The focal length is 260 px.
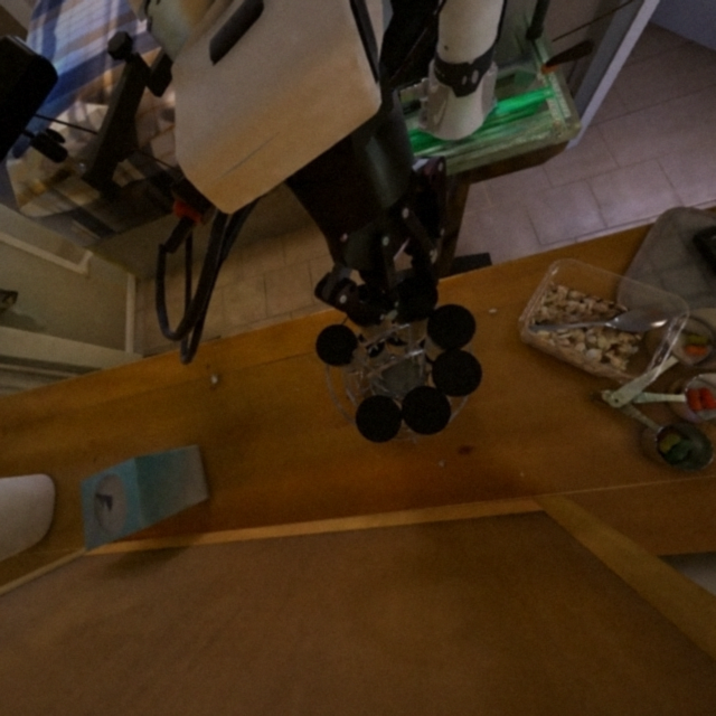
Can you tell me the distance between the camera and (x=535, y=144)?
0.66m

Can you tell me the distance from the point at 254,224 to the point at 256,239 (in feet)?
0.47

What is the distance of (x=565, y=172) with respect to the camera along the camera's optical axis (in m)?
1.38

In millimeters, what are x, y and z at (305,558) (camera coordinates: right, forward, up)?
(-70, 350, -272)

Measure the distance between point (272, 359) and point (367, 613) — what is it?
43.0 centimetres

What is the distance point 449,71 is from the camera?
20.81 inches

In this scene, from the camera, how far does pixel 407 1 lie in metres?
0.60

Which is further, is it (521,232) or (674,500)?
(521,232)

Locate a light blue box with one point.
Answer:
[126,483]

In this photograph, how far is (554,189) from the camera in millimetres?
1376

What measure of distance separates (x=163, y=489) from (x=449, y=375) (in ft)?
1.67

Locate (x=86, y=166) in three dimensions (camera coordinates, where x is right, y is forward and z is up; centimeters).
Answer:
(-41.0, 39.1, 29.0)

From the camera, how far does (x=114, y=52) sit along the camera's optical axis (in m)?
0.40

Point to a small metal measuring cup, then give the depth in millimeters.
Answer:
(704, 458), 349 millimeters

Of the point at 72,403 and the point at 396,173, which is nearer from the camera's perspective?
the point at 396,173

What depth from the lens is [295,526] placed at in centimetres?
45.4

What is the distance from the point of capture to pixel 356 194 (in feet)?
0.44

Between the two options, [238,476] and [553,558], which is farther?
[238,476]

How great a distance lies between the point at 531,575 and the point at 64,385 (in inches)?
40.29
